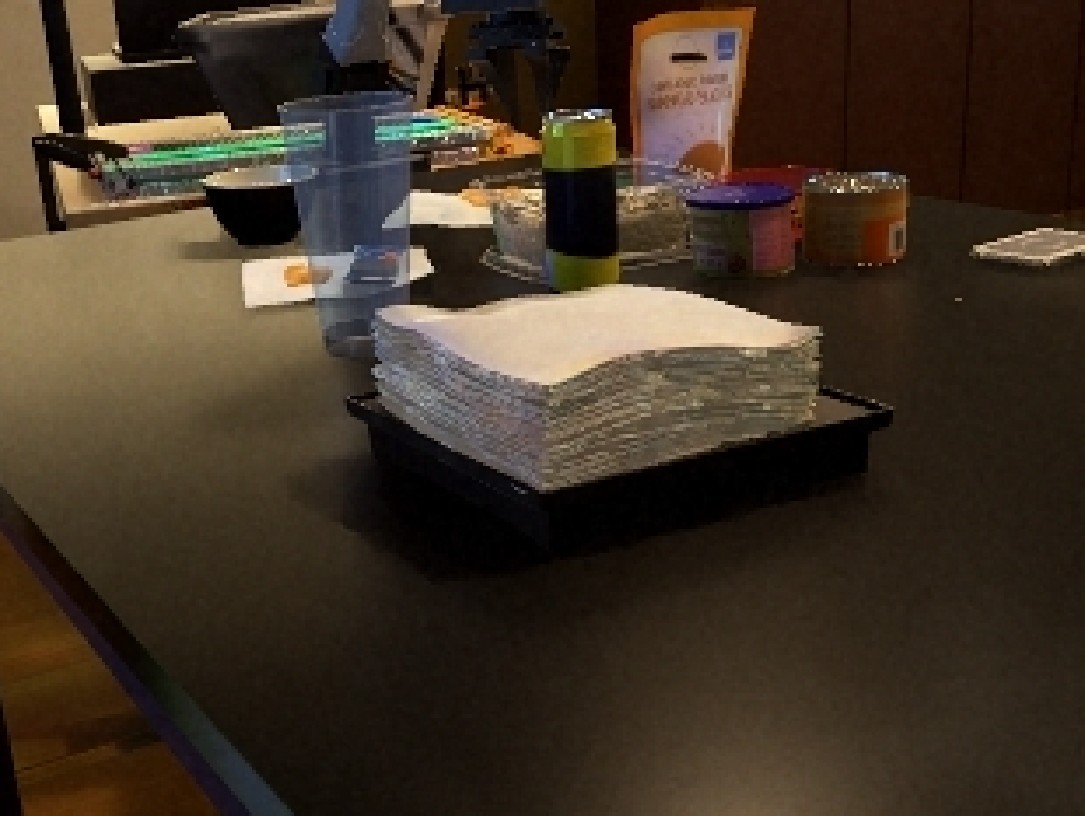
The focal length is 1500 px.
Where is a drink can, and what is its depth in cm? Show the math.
Pixel: (572, 250)
Edges: (542, 201), (616, 201)
Size in pixels = 616 - 542 = 74 px
True size ~ 5.6 cm
Distance from the camera = focal length * true size / size in pixels = 1500 * 5.6 / 74 = 113.5 cm
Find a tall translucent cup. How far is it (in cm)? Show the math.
Pixel: (341, 152)
Edges: (344, 94), (344, 357)
Size in pixels = 357 - 94 = 263 px
True size ~ 19.1 cm
Distance from the camera = focal length * true size / size in pixels = 1500 * 19.1 / 263 = 108.9 cm
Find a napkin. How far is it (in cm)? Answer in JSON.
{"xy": [642, 316], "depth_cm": 79.2}
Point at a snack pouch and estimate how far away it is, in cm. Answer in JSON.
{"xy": [701, 82], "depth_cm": 137.7}
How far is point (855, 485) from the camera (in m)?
0.787
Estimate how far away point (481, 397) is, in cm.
75.1
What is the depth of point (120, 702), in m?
2.174
